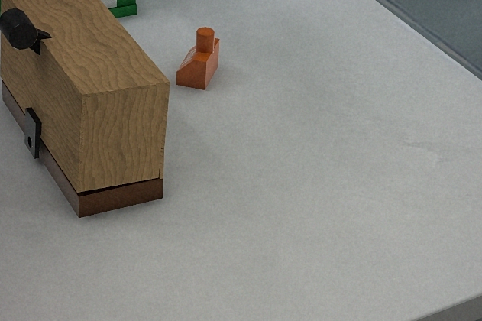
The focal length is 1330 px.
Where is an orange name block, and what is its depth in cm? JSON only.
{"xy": [206, 65], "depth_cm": 104.6}
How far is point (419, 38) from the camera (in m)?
1.158
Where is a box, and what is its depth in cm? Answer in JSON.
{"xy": [52, 36], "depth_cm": 91.5}
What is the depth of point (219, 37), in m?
1.134
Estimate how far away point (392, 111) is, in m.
1.051
